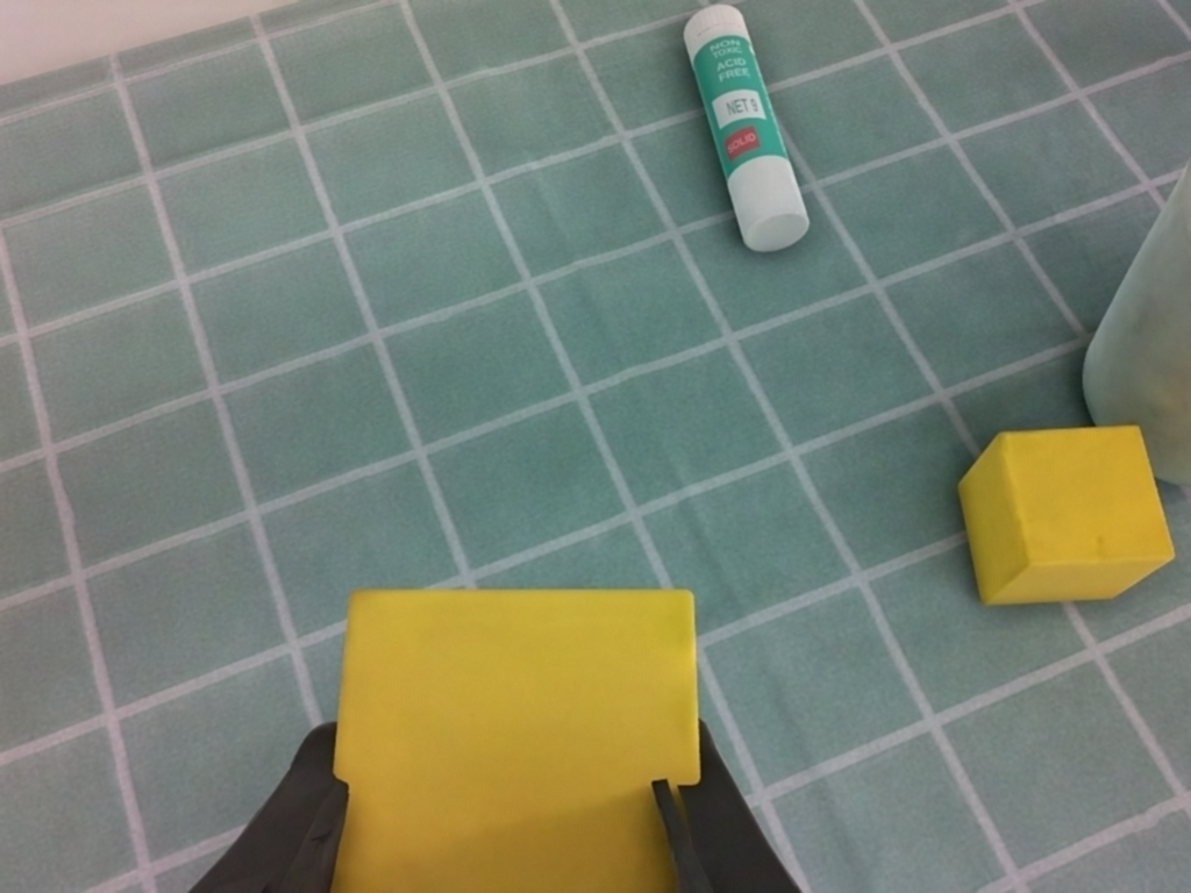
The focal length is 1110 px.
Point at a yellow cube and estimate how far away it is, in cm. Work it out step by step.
Position in the image: (1027, 527)
Edges: (965, 520), (1161, 509)
Apparent span = √((1161 − 965)² + (520 − 509)²) = 196 px
Physical span ≈ 4.7 cm
Distance from the camera = focal length × physical span ÷ apparent span = 1110 × 4.7 ÷ 196 = 26.6 cm
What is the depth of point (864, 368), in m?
0.316
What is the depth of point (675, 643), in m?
0.109
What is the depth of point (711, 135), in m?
0.350
